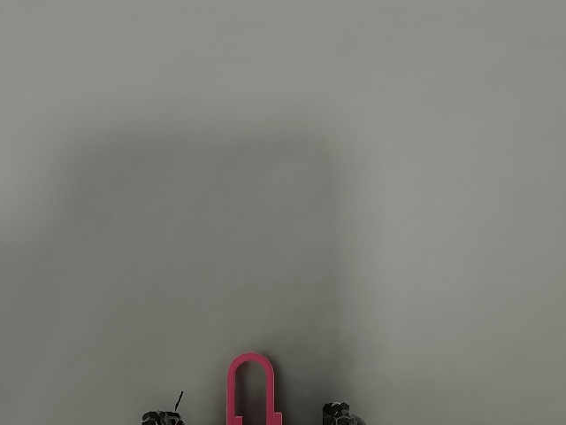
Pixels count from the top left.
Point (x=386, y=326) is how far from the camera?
10.9 cm
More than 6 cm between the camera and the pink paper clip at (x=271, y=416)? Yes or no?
yes
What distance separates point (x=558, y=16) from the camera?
11.1 cm
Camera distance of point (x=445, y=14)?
11.1 cm
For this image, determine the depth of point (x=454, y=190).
11.0 cm
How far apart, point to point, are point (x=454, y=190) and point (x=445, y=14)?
2.6 cm
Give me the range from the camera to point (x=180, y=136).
11.0 cm
